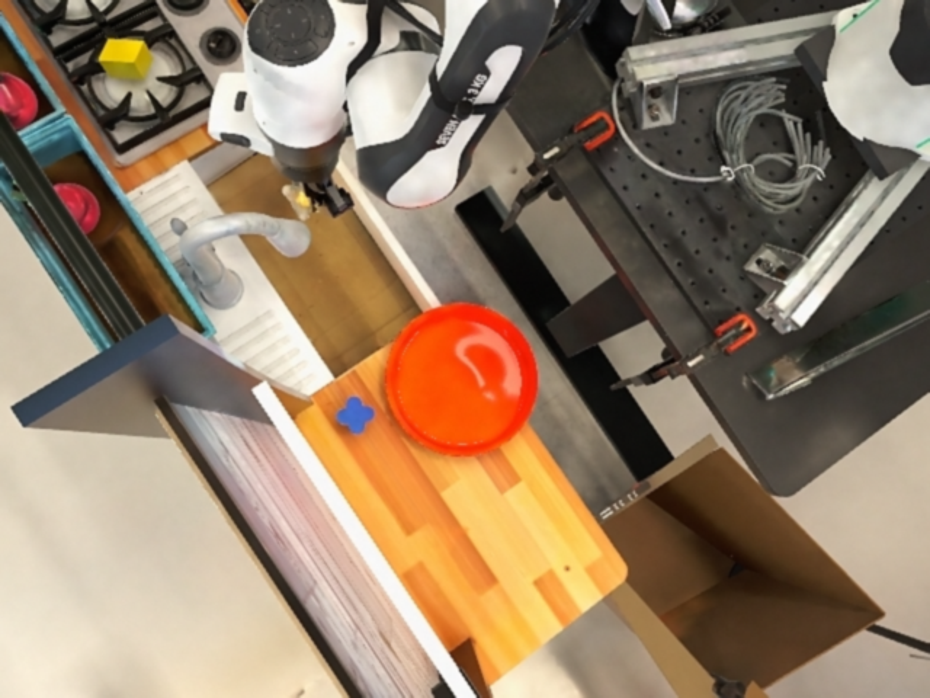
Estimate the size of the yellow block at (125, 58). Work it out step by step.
Real size: about 5.9 cm
Edge pixels: (99, 57), (152, 60)
Apparent size = sqrt((152 - 99)^2 + (60 - 57)^2) = 53 px
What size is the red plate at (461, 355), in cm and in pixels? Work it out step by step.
Real size: about 18.2 cm
Edge pixels: (461, 304), (461, 456)
Apparent size = 456 - 304 = 152 px
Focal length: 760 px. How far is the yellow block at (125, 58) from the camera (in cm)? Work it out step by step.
Distance from the camera = focal length * real size / apparent size = 760 * 5.9 / 53 = 84.6 cm
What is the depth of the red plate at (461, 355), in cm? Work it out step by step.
Distance from the camera = focal length * real size / apparent size = 760 * 18.2 / 152 = 91.0 cm
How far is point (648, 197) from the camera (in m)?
0.83
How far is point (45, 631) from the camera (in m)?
1.36
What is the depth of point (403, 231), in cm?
152.6
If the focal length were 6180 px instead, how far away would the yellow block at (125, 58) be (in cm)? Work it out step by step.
Distance from the camera = focal length * real size / apparent size = 6180 * 5.9 / 53 = 688.0 cm
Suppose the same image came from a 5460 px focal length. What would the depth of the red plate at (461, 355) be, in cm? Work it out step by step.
Distance from the camera = focal length * real size / apparent size = 5460 * 18.2 / 152 = 653.8 cm
